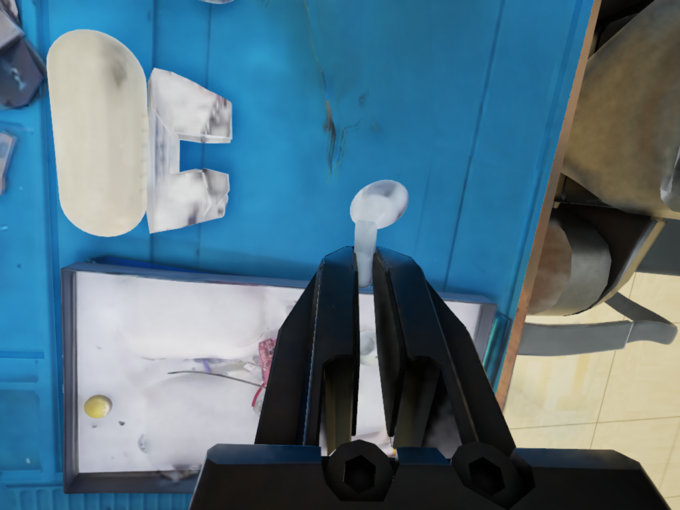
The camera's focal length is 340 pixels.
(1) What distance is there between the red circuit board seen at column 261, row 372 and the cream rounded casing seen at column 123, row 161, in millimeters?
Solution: 105 millimeters
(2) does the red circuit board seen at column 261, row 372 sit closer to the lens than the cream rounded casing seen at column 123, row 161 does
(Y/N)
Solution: N
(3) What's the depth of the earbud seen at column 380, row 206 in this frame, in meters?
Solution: 0.092 meters
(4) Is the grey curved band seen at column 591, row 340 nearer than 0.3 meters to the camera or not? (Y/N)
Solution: N
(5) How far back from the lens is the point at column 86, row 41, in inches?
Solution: 3.5 inches
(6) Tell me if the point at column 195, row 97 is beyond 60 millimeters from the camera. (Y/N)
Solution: Y
